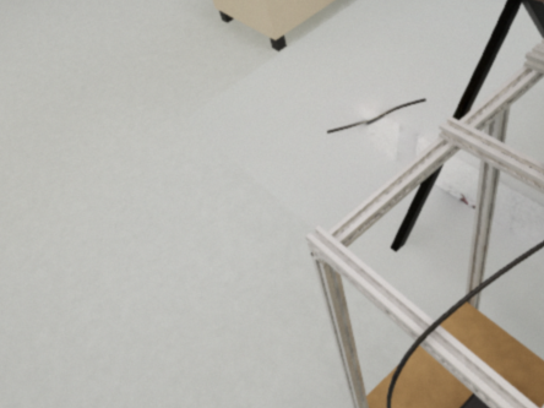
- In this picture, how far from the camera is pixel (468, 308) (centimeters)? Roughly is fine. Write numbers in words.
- One hundred six centimetres.
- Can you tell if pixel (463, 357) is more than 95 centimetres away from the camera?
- No.
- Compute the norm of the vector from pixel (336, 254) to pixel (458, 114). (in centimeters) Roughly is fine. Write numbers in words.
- Seventy-six centimetres.
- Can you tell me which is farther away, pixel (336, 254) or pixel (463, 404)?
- Pixel (463, 404).
